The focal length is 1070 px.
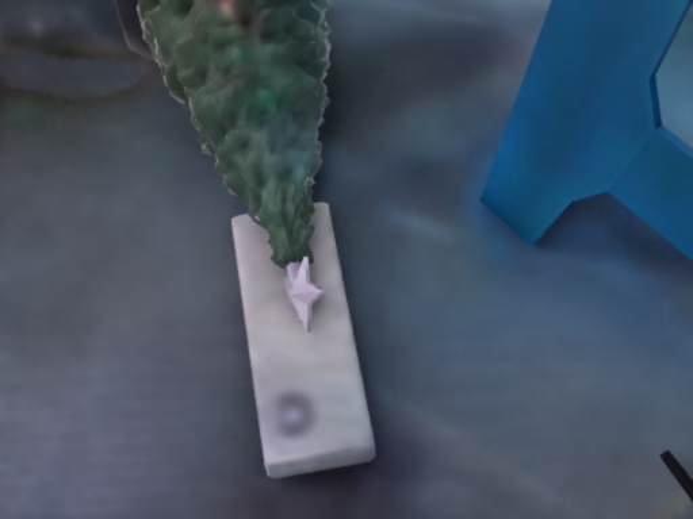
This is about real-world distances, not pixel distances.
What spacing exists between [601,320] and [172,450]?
21.7 cm

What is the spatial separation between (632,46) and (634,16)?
0.043ft

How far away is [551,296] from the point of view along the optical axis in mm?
537

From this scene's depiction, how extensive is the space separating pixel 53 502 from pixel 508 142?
27.2cm

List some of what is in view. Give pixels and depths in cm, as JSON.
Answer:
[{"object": "tree", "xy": [248, 65], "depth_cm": 52.6}]

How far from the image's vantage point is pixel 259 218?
519 millimetres

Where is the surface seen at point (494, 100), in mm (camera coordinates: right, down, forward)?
(83, -89, 602)

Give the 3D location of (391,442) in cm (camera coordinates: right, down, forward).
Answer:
(2.1, 8.5, 50.0)

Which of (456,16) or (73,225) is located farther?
(456,16)

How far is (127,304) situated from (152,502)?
10.5cm

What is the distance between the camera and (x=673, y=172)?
0.437 meters

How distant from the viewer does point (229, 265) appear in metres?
0.553

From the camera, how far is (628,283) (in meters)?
0.539

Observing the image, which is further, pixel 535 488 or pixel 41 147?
pixel 41 147

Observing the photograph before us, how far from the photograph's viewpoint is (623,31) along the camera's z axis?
16.38 inches

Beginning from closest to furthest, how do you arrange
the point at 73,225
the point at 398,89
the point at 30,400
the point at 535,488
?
the point at 535,488 < the point at 30,400 < the point at 73,225 < the point at 398,89

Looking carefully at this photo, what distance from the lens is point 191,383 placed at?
51.9 centimetres

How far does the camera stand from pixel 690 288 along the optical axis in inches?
21.10
